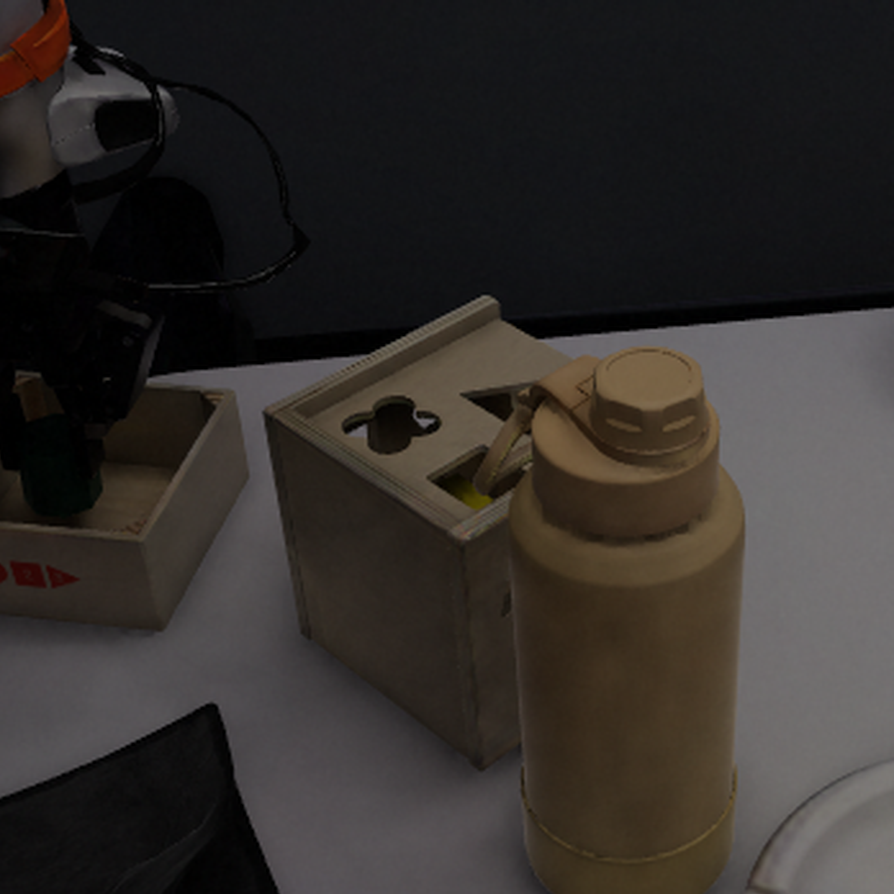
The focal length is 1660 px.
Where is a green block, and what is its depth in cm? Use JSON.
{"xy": [57, 486], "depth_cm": 86.7}
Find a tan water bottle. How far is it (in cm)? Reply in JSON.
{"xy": [602, 661], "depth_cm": 61.4}
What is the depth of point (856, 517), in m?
0.930
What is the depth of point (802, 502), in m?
0.940
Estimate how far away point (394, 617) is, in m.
0.765
